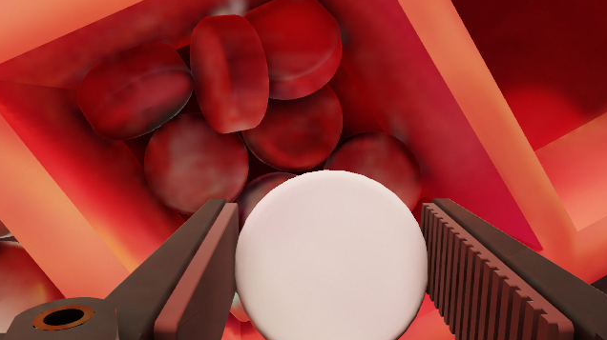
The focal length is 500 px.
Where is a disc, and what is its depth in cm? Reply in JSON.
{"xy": [156, 90], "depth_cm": 21.4}
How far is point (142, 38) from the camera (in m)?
0.196
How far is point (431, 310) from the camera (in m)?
0.178
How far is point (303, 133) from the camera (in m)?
0.243
